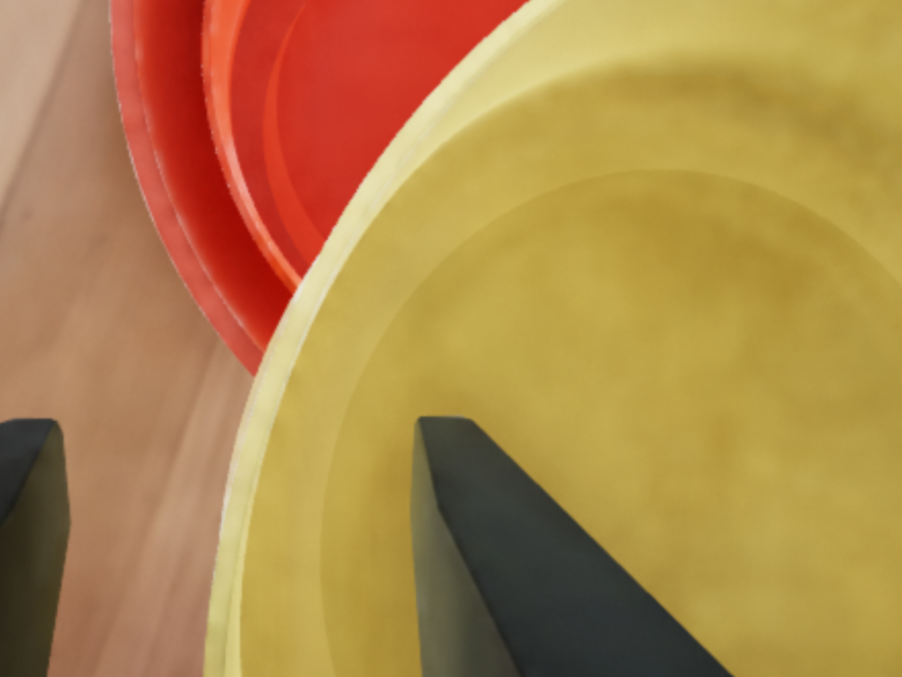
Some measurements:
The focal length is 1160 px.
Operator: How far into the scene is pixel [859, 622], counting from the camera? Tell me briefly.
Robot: It's about 12.9 cm away.
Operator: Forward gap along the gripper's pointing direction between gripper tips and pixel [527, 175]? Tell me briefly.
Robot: Estimated 4.2 cm.
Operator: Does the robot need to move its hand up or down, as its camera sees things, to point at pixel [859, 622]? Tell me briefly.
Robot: Looks like down.
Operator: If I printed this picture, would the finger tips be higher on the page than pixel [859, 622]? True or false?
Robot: True.
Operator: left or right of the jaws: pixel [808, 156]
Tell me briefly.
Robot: Right, as far as I can tell.
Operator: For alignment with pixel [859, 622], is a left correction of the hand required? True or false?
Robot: false
